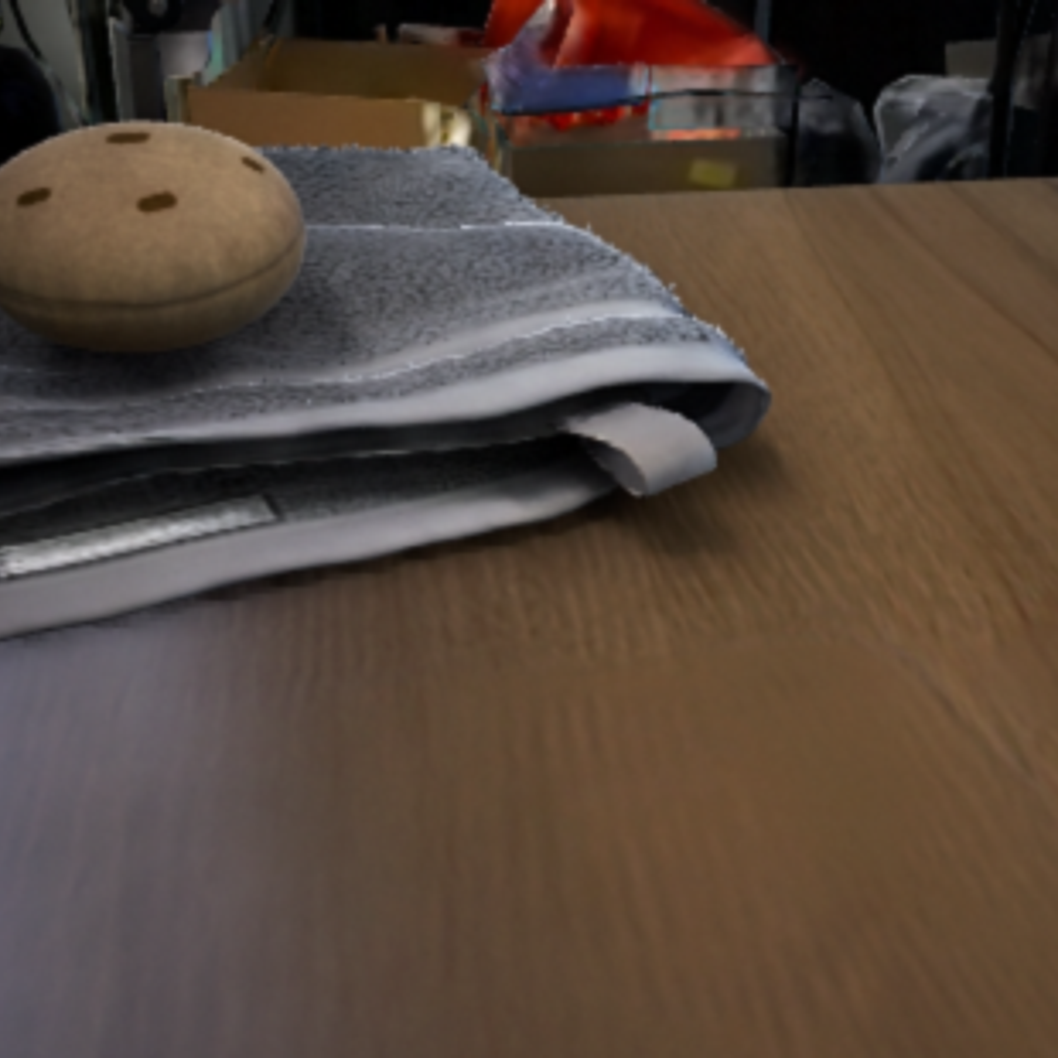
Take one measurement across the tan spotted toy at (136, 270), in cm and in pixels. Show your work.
True size ≈ 4.0 cm
Endpoints: (136, 122), (136, 351)
Apparent size = 351 − 122 = 229 px
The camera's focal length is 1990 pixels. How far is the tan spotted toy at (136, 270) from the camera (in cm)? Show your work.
Depth = focal length × true size ÷ apparent size = 1990 × 4.0 ÷ 229 = 34.8 cm
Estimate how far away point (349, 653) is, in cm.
29.6
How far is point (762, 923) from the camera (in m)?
0.238
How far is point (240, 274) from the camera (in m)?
0.336
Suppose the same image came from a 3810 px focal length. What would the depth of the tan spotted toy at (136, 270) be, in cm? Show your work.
Depth = focal length × true size ÷ apparent size = 3810 × 4.0 ÷ 229 = 66.6 cm
